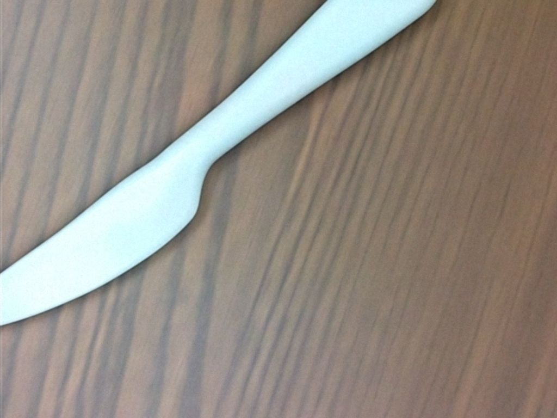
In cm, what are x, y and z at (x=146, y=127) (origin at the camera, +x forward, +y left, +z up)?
(35.9, 3.9, 2.4)

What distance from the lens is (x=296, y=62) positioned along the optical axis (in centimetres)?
35.7

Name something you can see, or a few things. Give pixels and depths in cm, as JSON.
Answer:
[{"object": "table knife", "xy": [299, 62], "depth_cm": 35.8}]

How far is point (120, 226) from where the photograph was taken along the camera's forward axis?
35.1 cm

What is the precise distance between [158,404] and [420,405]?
80 mm

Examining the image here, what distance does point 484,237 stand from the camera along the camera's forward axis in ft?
1.231

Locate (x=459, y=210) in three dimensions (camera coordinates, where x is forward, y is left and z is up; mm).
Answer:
(374, -56, 0)

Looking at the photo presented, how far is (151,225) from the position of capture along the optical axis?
1.157 feet

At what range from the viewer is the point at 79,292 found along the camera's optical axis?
1.147 feet

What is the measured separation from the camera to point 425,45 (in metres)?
0.374

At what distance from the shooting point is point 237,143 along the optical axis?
0.358 metres

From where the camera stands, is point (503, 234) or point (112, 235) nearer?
point (112, 235)

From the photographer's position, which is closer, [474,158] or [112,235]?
[112,235]

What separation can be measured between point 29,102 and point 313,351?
11.1 cm

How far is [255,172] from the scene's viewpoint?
14.32 inches

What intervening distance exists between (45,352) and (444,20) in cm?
15.6

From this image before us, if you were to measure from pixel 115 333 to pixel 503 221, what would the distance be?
0.123 meters
